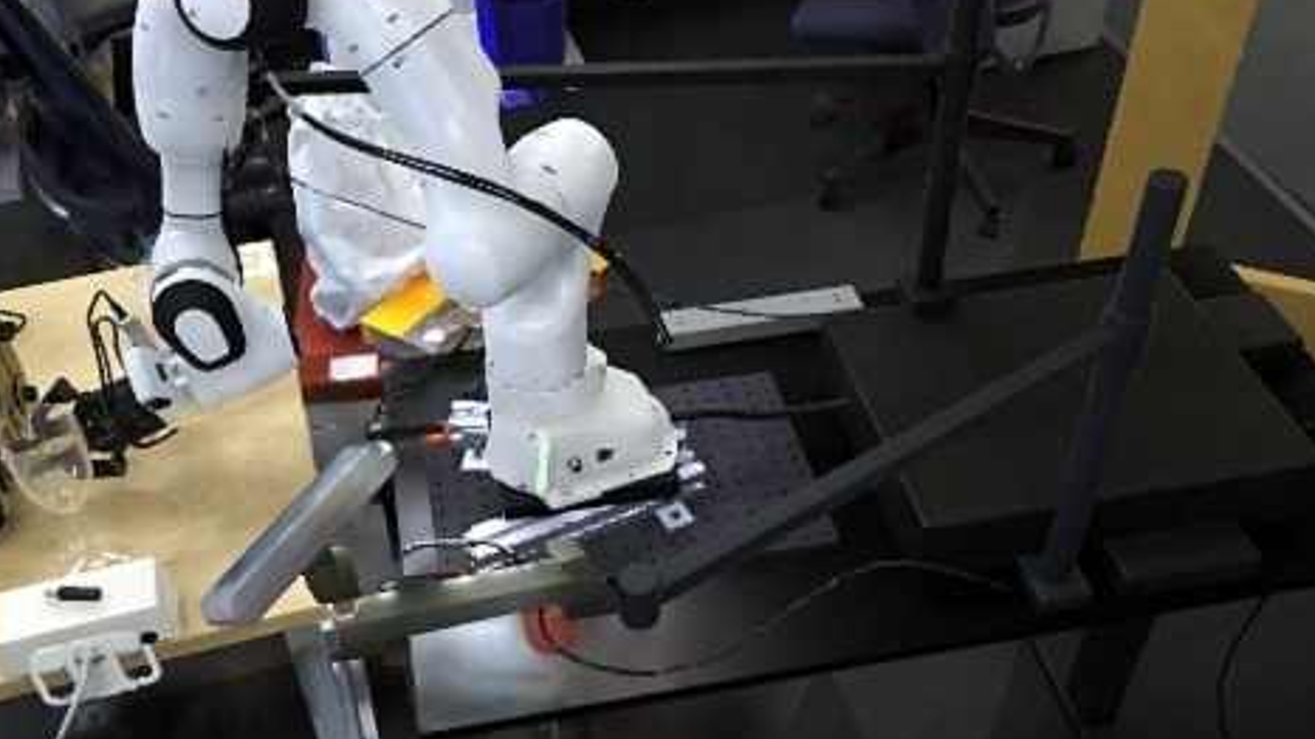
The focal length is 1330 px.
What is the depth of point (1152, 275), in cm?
114.9
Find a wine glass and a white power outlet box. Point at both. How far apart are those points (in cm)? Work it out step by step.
Wine glass: pixel (29, 441), depth ≈ 142.1 cm
White power outlet box: pixel (71, 633), depth ≈ 138.2 cm
Offset in the image plane ≈ 21.0 cm
Depth offset = 142.1 − 138.2 = 3.9 cm
Total distance = √(offset in the image plane² + depth offset²) = √(21.0² + 3.9²) = 21.4 cm
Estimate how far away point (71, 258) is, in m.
3.27
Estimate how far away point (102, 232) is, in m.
3.34
